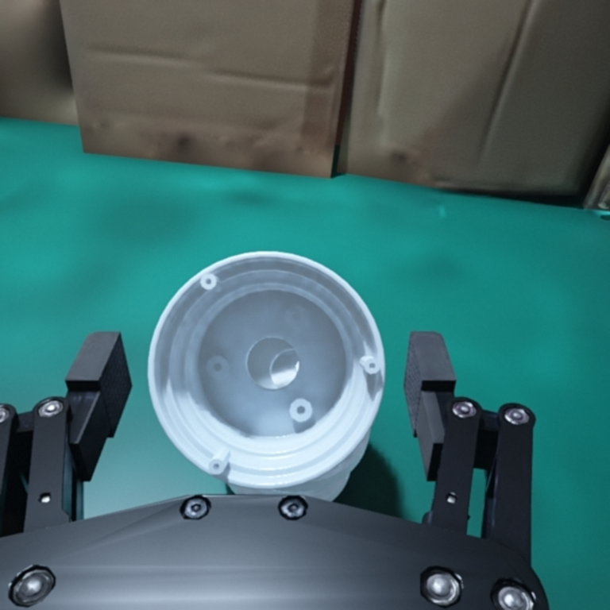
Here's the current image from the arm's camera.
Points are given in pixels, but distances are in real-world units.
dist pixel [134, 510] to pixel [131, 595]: 1.5 centimetres
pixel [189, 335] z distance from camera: 15.7 centimetres
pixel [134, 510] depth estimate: 9.7 centimetres
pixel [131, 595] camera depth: 8.5 centimetres
